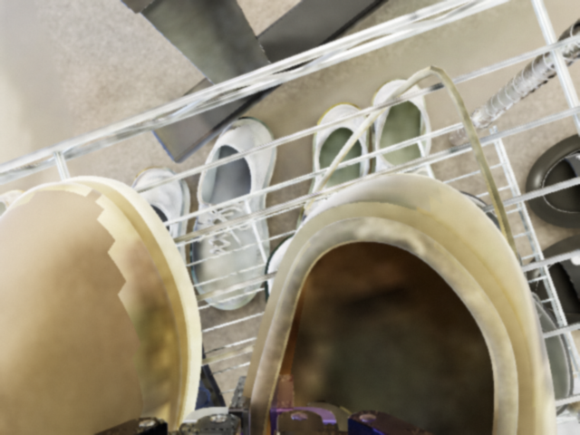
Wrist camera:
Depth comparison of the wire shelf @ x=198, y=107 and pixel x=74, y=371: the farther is the wire shelf @ x=198, y=107.
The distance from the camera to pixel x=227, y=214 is 732 mm.
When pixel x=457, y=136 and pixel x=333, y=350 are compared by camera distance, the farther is pixel x=457, y=136.
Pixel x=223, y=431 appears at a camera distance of 132 mm.
